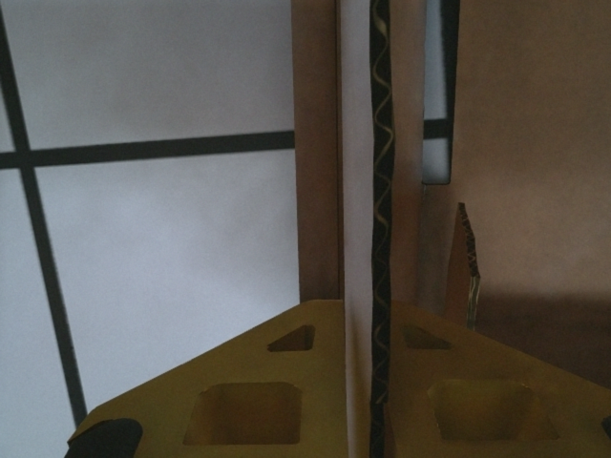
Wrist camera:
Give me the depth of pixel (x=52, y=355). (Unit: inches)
7.3 in
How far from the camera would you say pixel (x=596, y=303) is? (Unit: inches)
6.1 in
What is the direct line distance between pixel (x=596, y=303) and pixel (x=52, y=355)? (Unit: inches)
5.2 in
